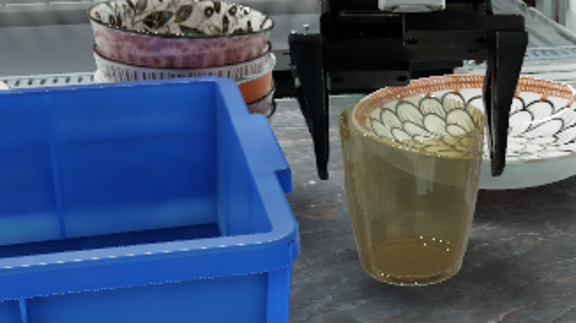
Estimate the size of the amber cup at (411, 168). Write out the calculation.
Physical size ≈ 11.5 cm
Opposite edges: (411, 95), (411, 285)
Apparent size = 285 - 95 = 190 px
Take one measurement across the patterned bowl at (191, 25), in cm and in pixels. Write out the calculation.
Physical size ≈ 10.8 cm
Opposite edges: (94, 31), (270, 31)
Apparent size = 270 - 94 = 176 px
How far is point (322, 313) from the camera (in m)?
0.558
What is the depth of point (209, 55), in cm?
63.7
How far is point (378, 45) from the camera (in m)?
0.619
